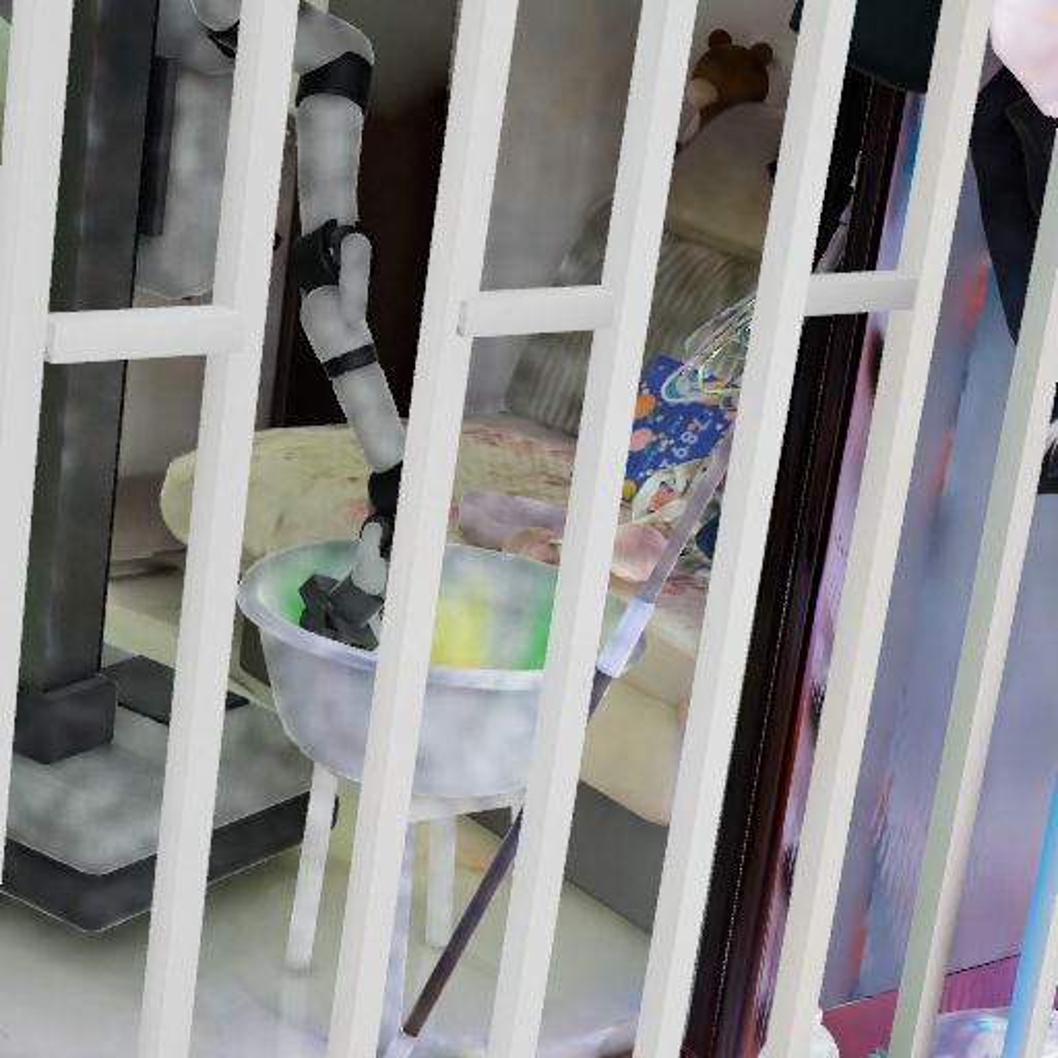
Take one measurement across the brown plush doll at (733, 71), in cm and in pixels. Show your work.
Real size ~ 11.8 cm
Endpoints: (694, 67), (768, 76)
Size in the image = sqrt((768 - 694)**2 + (76 - 67)**2) = 75 px
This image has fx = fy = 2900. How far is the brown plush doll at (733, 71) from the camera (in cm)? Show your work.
Distance from the camera = focal length * real size / size in the image = 2900 * 11.8 / 75 = 456.3 cm
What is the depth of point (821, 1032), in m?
3.232
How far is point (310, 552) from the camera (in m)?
3.537
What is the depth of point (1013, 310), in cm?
270.6
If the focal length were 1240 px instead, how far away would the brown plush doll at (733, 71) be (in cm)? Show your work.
Distance from the camera = focal length * real size / size in the image = 1240 * 11.8 / 75 = 195.1 cm
